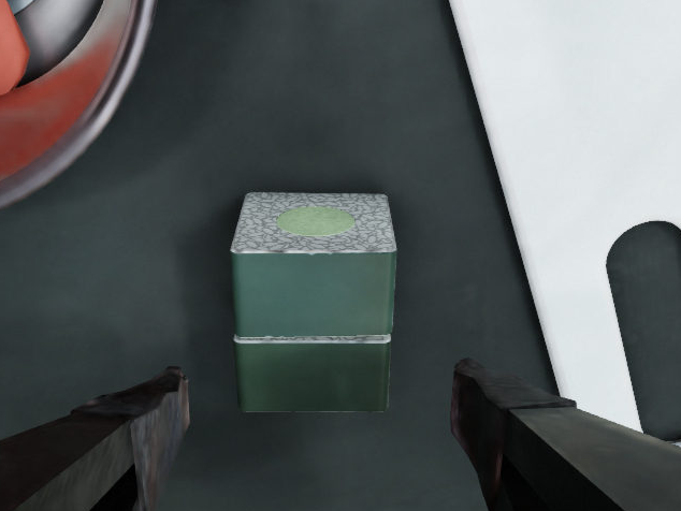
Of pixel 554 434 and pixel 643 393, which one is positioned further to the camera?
pixel 643 393

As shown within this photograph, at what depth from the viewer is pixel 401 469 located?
23.3 cm

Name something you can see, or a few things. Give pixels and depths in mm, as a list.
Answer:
- green block [335, 268]: 156 mm

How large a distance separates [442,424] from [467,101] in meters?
0.103

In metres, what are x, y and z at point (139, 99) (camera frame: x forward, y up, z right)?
(0.178, 0.039, -0.050)

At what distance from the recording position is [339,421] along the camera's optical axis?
22.4 cm

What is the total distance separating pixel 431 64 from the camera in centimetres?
17.4

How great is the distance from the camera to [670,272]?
20.1 cm

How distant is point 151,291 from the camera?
202 millimetres

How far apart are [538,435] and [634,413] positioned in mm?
128

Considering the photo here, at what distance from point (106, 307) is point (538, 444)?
14.0cm

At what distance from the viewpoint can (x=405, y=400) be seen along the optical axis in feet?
0.723

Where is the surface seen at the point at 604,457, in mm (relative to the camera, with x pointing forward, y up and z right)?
(94, -27, 35)

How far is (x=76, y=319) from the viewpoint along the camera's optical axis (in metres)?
0.206

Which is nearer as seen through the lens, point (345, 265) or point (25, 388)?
point (345, 265)

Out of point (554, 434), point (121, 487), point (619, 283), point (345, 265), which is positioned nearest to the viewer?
point (554, 434)

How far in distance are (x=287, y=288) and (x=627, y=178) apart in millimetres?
93

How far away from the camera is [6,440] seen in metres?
0.106
